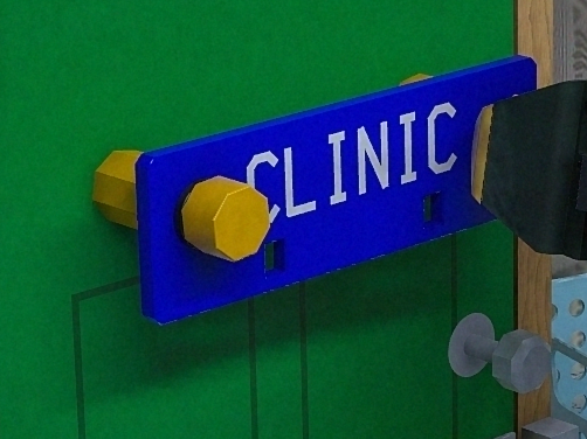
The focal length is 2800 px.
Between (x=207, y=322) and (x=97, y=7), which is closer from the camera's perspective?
(x=97, y=7)

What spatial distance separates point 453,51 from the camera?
1.059 meters

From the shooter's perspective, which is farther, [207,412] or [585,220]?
[207,412]

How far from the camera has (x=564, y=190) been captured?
0.950 meters

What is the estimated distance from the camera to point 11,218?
933 mm

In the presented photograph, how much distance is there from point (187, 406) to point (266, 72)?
123mm

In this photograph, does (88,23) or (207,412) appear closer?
(88,23)

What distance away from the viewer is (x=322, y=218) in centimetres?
97.0

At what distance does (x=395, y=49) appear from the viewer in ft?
3.406

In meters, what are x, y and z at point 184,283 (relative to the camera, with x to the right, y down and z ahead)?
(-0.036, 0.021, 0.933)

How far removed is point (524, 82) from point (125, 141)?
158 millimetres

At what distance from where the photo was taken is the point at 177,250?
927 mm

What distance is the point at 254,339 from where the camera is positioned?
40.14 inches

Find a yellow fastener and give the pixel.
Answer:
(223, 222)

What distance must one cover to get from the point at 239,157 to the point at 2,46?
87 mm

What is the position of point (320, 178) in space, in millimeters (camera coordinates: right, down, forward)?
(9, -14, 965)

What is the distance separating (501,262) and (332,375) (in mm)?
94

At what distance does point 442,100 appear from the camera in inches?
39.29
